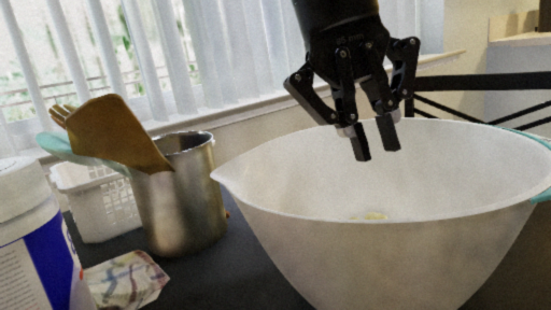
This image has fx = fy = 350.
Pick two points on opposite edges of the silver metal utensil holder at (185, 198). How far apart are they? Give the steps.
Actual span ~ 20.6 cm
Edges: (166, 134), (186, 256)
Span in the image = sqrt((186 - 166)**2 + (256 - 134)**2) = 124 px
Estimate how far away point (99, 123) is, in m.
0.386
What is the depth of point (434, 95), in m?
1.558
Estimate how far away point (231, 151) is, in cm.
101.1
